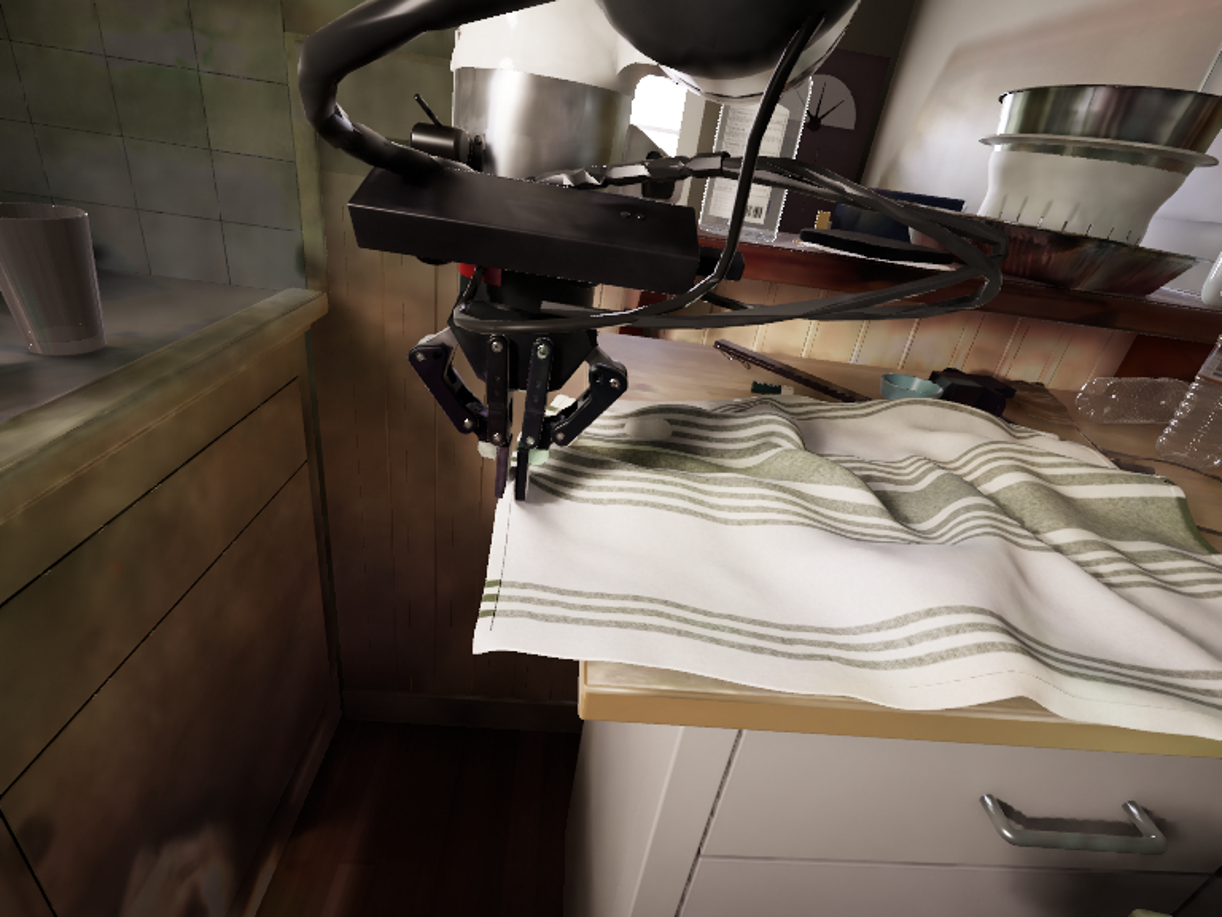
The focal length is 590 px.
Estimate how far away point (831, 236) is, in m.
0.706
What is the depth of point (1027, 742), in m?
0.312
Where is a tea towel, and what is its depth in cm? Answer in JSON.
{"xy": [926, 521], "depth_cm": 45.6}
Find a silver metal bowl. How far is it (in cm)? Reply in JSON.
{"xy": [1133, 123], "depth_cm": 68.0}
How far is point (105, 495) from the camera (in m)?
0.531
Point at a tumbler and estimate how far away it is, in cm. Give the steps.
Position in the image: (50, 250)
Edges: (36, 204), (59, 354)
Span in pixels = sqrt((59 - 36)**2 + (354 - 204)**2) = 152 px
Physical span ~ 14.2 cm
Distance = focal length * physical span / span in pixels = 590 * 14.2 / 152 = 55.1 cm
